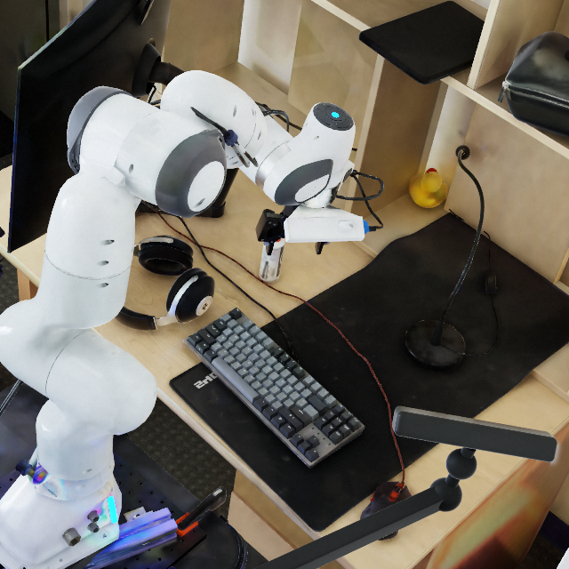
In this photo, of the headphones at pixel <196, 282> and the yellow rubber duck at pixel <428, 185>, the more distant one is the yellow rubber duck.
The distance between the camera and the black inline cable module at pixel <488, 276> comes out to 2.24 m.
The distance from the camera to point <463, 61> is 1.94 m.
When point <399, 188> and the black gooseneck desk lamp at pixel <428, 357> are compared by distance to the camera, the closer is the black gooseneck desk lamp at pixel <428, 357>.
Measured in 3D, the distance from the headphones at pixel <196, 282> to point <313, 391> is 0.30 m.
From the lens, point <236, 448> is about 1.89 m away.
Measured from the camera, point <214, 372> is 1.99 m away.
From the camera's viewpoint, the closer of point <313, 391> and point <542, 279> is point <313, 391>.
